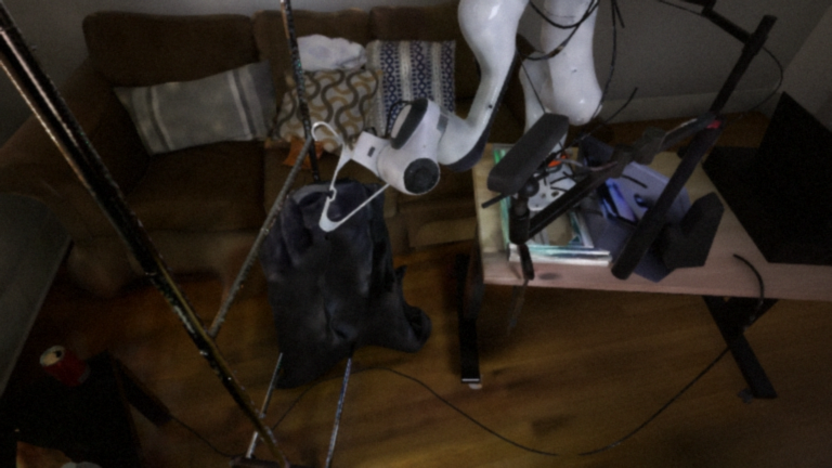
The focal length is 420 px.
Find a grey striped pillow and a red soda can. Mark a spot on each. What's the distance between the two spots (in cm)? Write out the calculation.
Grey striped pillow: at (163, 106), depth ≈ 183.9 cm
Red soda can: at (75, 373), depth ≈ 113.1 cm
Offset in the image plane ≈ 94.0 cm
Depth offset = 183.9 − 113.1 = 70.8 cm
Total distance = √(offset in the image plane² + depth offset²) = √(94.0² + 70.8²) = 117.7 cm
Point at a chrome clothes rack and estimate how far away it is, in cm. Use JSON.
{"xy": [133, 234], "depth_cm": 57.4}
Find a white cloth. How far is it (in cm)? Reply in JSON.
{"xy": [354, 56], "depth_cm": 188.2}
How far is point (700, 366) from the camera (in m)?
1.77
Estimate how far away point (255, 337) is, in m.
1.79
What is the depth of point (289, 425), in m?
1.54
